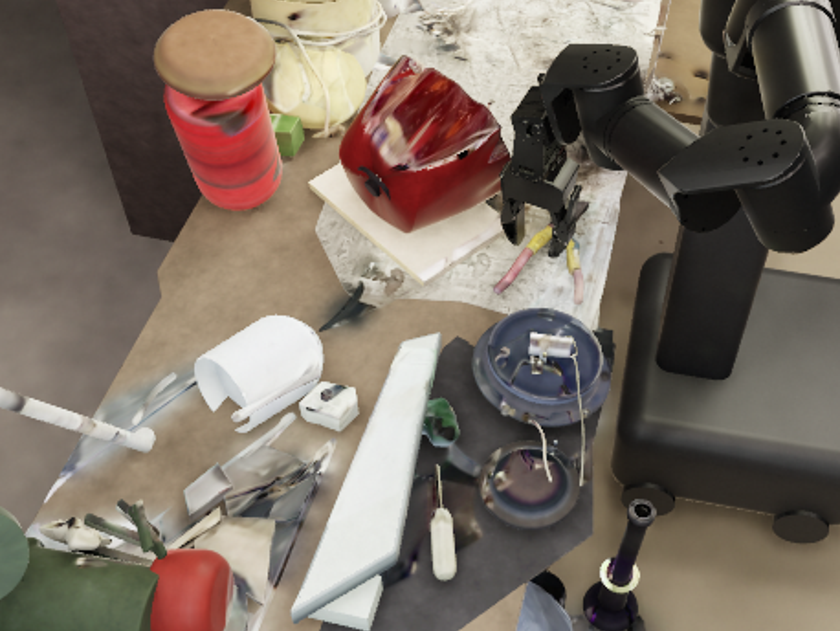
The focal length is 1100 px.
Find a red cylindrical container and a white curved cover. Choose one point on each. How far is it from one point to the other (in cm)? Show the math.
Red cylindrical container: at (193, 57), depth ≈ 133.2 cm
White curved cover: at (250, 373), depth ≈ 126.2 cm
Difference across the image ≈ 38.9 cm
Depth difference = 133.2 - 126.2 = 7.0 cm
Straight-line distance = sqrt(difference across the image^2 + depth difference^2) = sqrt(38.9^2 + 7.0^2) = 39.5 cm
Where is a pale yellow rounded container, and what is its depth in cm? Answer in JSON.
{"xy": [334, 50], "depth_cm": 166.4}
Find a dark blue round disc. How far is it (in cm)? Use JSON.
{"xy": [574, 376], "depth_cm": 133.0}
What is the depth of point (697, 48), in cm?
223.4
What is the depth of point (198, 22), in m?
1.366
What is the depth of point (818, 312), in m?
2.087
